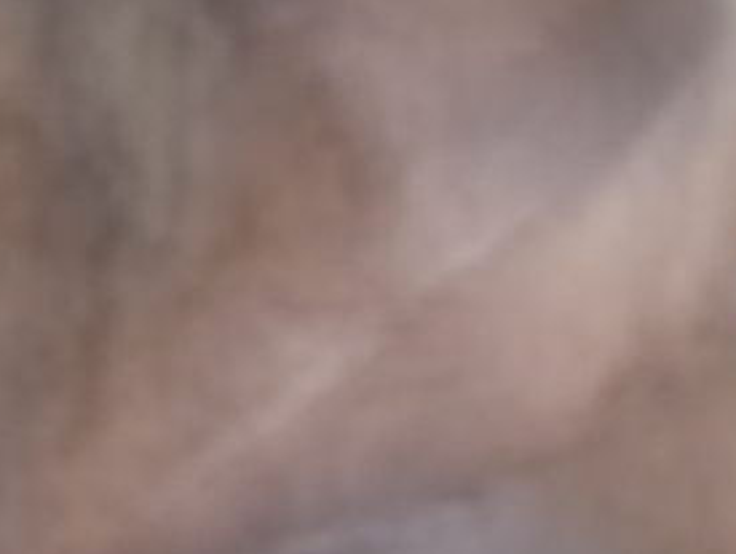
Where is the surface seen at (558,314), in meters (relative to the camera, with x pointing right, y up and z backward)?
(0.012, -0.002, -0.120)

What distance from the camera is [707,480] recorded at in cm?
12.8

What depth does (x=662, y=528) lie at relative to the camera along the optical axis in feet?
0.408

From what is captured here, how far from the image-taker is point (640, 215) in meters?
0.122

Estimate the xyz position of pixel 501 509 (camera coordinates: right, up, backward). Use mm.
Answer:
(8, -14, -120)

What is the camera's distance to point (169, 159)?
12.3 cm

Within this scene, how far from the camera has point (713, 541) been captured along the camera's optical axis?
126 millimetres

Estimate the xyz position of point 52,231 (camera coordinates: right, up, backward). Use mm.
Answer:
(-21, 3, -128)

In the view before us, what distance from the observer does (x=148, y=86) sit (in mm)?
123

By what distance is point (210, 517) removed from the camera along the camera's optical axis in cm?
11.8

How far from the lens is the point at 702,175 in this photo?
12.7 cm

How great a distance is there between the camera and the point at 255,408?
118 millimetres
